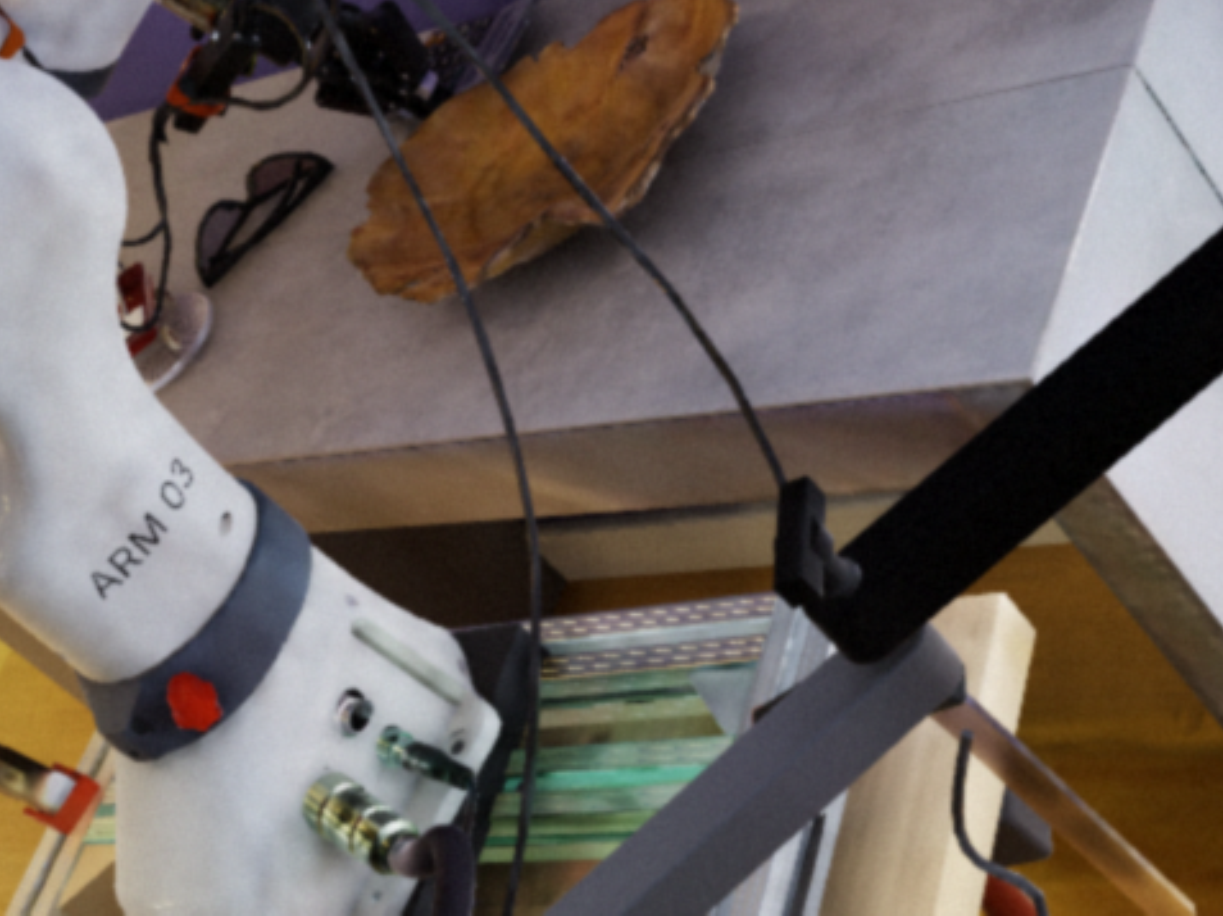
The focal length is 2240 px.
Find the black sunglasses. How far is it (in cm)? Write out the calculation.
Location: (206, 252)
Endpoints: (194, 263), (312, 152)
Size in the image = √((312 − 194)² + (263 − 152)²) = 162 px
True size ≈ 12.6 cm
Depth = focal length × true size / size in the image = 2240 × 12.6 / 162 = 174.2 cm
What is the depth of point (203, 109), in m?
1.60
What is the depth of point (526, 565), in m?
2.46
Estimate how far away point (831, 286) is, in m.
1.27
